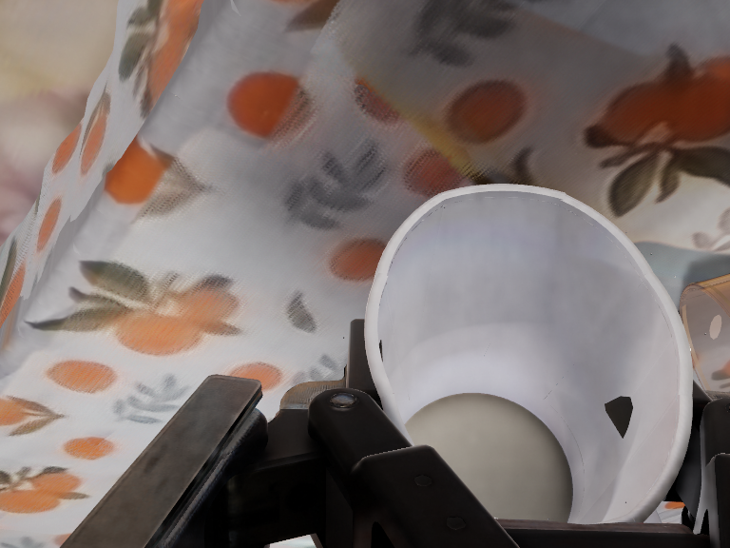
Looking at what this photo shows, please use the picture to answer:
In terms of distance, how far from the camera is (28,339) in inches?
9.66

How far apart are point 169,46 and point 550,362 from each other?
0.132 m

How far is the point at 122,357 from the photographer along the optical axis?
0.854 feet

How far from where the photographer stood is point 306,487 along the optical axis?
118mm

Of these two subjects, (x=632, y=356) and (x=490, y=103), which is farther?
(x=490, y=103)

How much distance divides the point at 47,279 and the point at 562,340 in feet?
0.522

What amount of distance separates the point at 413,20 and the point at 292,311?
115 millimetres

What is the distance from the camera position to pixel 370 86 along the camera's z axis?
0.190 m

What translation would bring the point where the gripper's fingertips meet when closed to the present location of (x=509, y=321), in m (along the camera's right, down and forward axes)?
(0.007, -0.007, 0.013)

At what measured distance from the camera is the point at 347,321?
0.265 meters

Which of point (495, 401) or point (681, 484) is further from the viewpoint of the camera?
point (495, 401)

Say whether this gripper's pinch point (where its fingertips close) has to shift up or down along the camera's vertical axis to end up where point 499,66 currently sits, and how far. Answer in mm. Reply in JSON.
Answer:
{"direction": "up", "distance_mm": 74}

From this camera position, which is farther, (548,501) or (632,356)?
(548,501)

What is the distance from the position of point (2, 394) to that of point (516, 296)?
19.6 centimetres

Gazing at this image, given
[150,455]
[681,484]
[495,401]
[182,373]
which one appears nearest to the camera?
[150,455]

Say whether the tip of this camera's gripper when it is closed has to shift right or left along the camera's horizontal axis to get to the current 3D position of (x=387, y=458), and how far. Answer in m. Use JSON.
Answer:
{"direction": "left", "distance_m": 0.027}

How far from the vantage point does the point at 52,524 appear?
1.148ft

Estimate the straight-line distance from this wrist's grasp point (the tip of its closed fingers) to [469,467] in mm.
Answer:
46

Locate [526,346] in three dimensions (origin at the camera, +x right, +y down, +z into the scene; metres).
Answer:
(0.043, 0.019, 0.192)

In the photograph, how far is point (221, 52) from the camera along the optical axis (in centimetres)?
17.7

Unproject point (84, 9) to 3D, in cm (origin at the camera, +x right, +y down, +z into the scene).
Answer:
(-16.3, -15.3, 42.1)

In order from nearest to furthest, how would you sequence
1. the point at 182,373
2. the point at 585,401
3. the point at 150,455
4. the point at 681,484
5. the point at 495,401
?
1. the point at 150,455
2. the point at 681,484
3. the point at 585,401
4. the point at 495,401
5. the point at 182,373

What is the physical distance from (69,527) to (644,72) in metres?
0.325

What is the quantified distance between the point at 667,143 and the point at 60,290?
7.68 inches

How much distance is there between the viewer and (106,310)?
9.46 inches

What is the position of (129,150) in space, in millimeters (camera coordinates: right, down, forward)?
(-64, -34, 199)

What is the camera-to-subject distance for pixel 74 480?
32.2 centimetres
